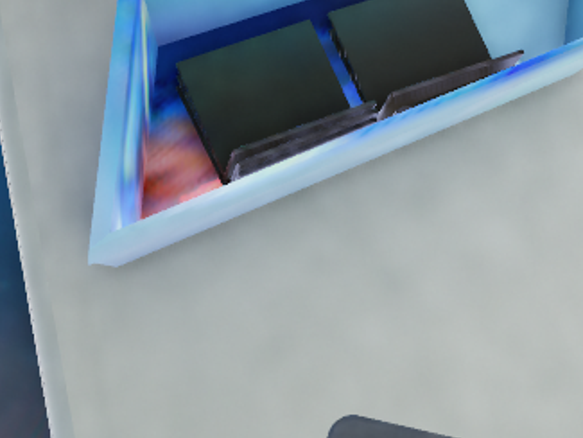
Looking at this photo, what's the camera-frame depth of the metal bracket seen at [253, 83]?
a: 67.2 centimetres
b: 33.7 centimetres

a: 67.2 centimetres

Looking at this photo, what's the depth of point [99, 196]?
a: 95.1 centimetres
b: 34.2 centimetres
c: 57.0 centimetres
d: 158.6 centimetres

c: 57.0 centimetres

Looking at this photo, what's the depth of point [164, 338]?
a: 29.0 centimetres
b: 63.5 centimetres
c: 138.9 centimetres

b: 63.5 centimetres

